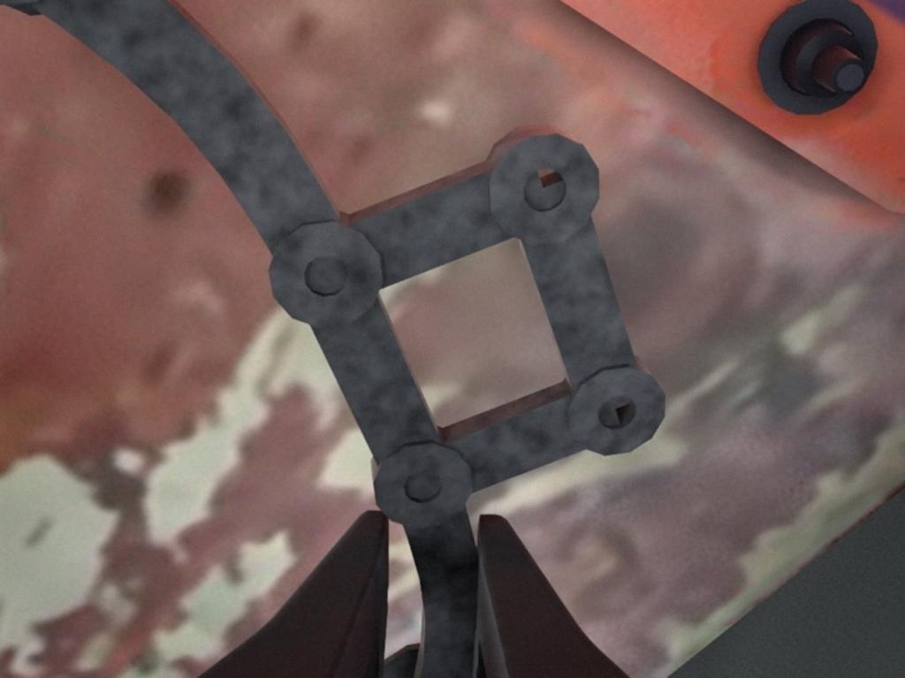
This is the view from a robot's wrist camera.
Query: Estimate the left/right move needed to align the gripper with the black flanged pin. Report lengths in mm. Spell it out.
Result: Forty-three millimetres right
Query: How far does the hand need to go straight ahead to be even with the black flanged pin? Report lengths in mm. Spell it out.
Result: Twenty-six millimetres
